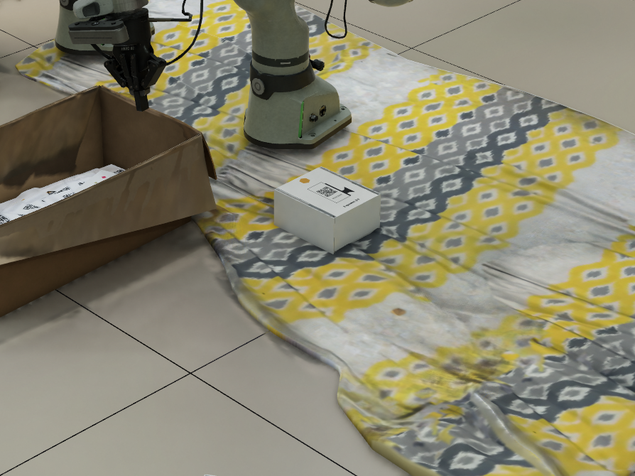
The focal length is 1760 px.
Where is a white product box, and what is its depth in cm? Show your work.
Location: (306, 214)
Opposite edges: (278, 187), (372, 231)
Size in pixels = sqrt((372 - 278)^2 + (231 - 187)^2) = 104 px
Physical size: about 18.7 cm
Depth = focal length * physical size / size in pixels = 1760 * 18.7 / 104 = 316.5 cm
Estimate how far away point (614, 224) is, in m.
3.194
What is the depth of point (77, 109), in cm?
328.4
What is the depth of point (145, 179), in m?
3.041
